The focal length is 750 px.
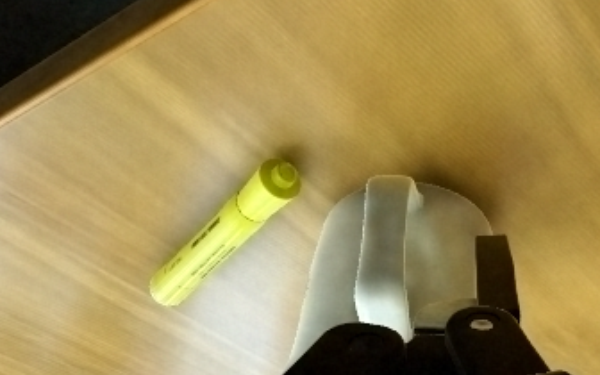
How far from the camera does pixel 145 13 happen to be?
28.0 cm

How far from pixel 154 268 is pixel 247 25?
17.6 cm

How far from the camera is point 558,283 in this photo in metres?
0.36

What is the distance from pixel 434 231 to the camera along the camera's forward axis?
287 mm

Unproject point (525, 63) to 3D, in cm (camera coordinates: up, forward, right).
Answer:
(4.3, 25.1, 7.9)

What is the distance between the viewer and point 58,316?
45.2 cm

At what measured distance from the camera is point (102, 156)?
328 millimetres

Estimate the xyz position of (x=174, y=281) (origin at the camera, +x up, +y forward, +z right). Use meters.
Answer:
(-0.043, 0.368, -0.056)

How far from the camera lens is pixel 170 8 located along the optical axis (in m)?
0.27

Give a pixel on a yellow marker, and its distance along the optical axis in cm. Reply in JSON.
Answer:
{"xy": [175, 284], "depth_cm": 36.9}

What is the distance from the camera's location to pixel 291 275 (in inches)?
15.19

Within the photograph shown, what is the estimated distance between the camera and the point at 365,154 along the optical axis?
0.30 m
